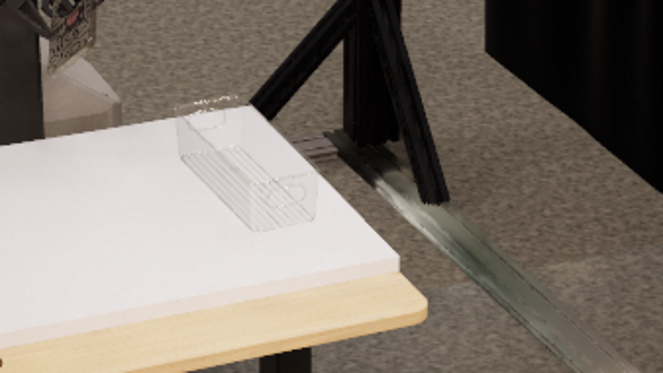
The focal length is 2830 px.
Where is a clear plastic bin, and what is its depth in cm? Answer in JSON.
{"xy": [265, 173], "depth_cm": 374.1}
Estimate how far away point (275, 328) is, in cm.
341.8
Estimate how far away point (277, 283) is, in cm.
348.6
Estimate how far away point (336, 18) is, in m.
4.988
